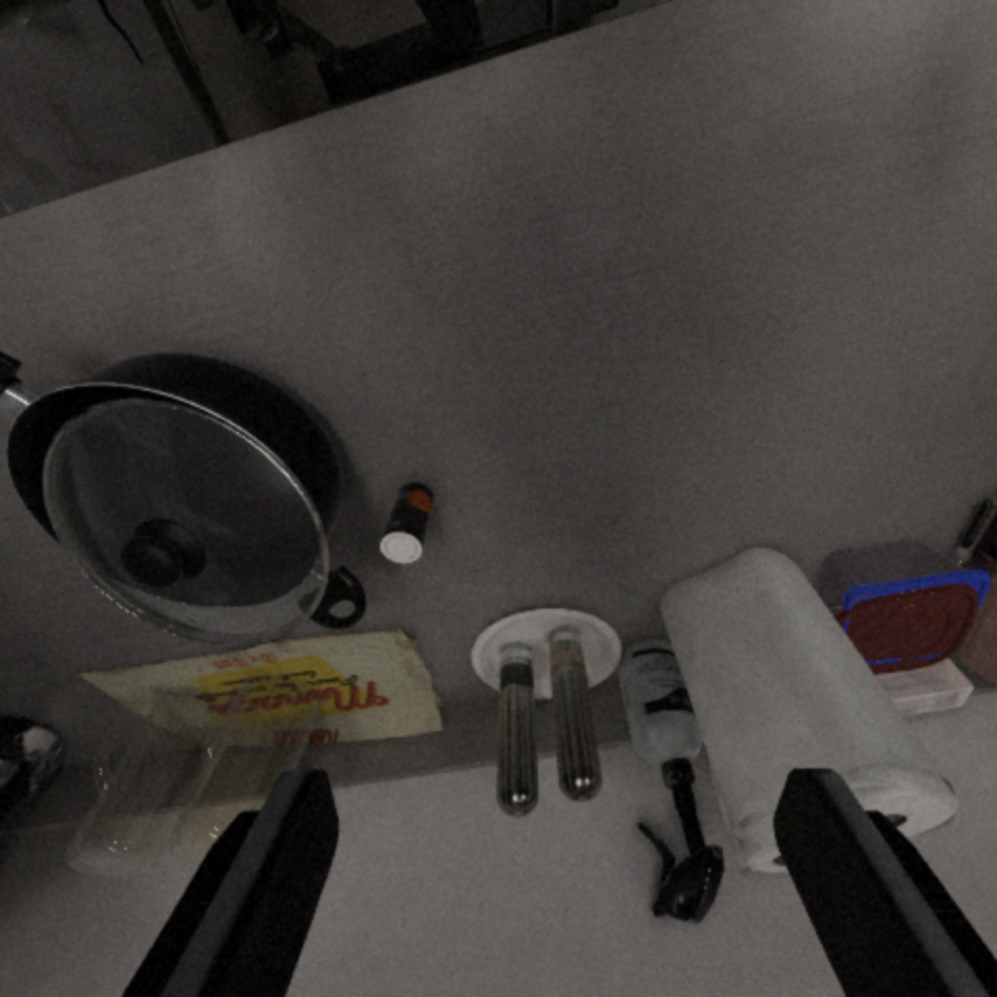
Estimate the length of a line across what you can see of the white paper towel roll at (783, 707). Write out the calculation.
True size ≈ 18.6 cm
Edges: (702, 735), (876, 677)
Size in the image = √((876 − 702)² + (735 − 677)²) = 183 px
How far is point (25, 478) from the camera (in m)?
0.38
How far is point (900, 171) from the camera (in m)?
0.35
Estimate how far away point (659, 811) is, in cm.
61.1
